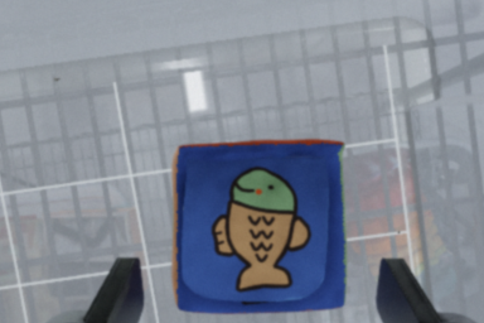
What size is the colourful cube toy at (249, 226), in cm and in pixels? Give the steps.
Real size ~ 7.8 cm
Edge pixels: (172, 226), (345, 226)
Size in pixels = 345 - 172 = 173 px
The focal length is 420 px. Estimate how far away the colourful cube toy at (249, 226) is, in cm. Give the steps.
Distance from the camera = focal length * real size / size in pixels = 420 * 7.8 / 173 = 18.9 cm
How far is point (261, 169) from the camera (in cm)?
18.4
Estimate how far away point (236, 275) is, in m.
0.184
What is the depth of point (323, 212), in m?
0.183
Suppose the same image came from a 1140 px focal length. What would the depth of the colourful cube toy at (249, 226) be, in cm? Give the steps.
Distance from the camera = focal length * real size / size in pixels = 1140 * 7.8 / 173 = 51.4 cm
